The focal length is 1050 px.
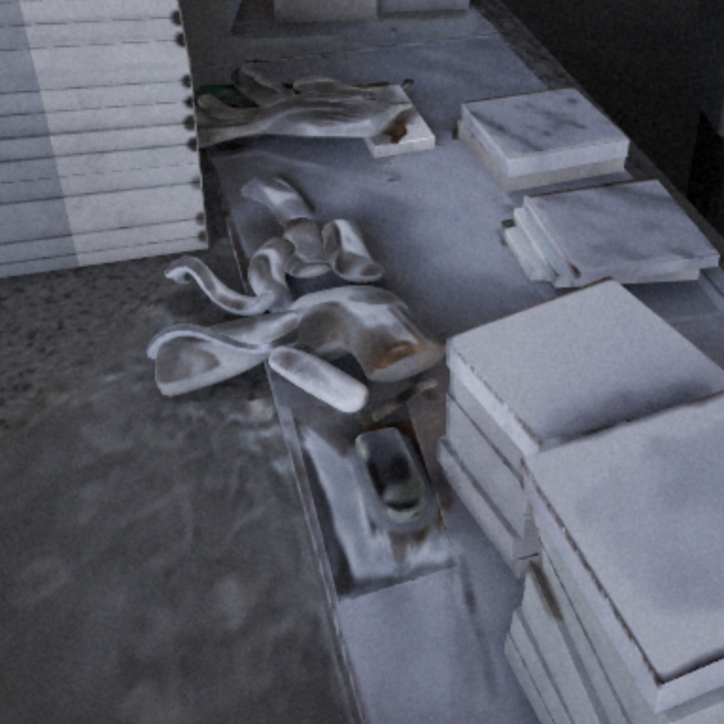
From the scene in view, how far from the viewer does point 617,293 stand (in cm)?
51.9

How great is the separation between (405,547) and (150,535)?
5.07 inches

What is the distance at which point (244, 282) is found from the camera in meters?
0.693

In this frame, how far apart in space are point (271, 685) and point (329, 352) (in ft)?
0.674

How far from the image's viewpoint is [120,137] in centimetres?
68.6

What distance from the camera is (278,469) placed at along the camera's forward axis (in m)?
0.574

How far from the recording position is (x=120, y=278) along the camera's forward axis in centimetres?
71.9

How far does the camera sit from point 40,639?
49.8cm

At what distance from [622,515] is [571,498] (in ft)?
0.063

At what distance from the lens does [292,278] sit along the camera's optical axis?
69.5cm

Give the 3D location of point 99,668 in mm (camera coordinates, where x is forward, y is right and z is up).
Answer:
(484, -114, -134)

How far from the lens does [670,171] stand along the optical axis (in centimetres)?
242.3

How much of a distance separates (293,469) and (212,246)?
0.772 ft

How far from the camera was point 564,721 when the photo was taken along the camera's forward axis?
41.3 cm

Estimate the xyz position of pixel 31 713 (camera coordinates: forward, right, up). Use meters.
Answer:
(0.469, -0.138, -0.148)

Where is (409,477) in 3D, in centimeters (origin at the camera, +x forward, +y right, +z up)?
(53.5, 2.5, -5.8)
